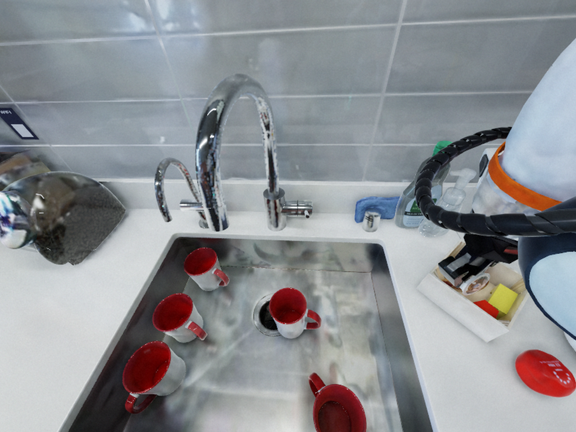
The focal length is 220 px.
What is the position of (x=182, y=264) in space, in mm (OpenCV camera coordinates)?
(-314, 146, 664)

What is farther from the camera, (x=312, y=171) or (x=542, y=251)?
(x=312, y=171)

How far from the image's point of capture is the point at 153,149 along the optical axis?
552 millimetres

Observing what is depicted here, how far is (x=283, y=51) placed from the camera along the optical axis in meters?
0.391

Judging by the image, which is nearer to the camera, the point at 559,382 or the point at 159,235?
the point at 559,382

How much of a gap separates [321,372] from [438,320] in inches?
11.14

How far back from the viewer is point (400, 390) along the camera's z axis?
0.452 m

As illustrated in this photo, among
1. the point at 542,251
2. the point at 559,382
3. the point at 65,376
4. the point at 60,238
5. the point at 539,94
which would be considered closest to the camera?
the point at 542,251

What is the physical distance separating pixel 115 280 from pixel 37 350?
6.23 inches

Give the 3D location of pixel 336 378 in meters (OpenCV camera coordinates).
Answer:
(0.111, 0.372, 0.507)

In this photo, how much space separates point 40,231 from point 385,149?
0.762 m

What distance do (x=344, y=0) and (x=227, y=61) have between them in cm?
21.2

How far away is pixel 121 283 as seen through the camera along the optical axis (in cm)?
51.1

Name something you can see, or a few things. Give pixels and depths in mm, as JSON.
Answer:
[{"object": "yellow block", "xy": [504, 294], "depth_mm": 418}, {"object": "red ball", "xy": [547, 369], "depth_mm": 321}, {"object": "faucet", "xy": [224, 93], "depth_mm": 261}]

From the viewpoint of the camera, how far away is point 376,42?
1.217ft

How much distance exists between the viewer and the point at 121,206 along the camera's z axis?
2.138 feet

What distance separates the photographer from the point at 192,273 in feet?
2.117

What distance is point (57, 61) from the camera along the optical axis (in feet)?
1.412
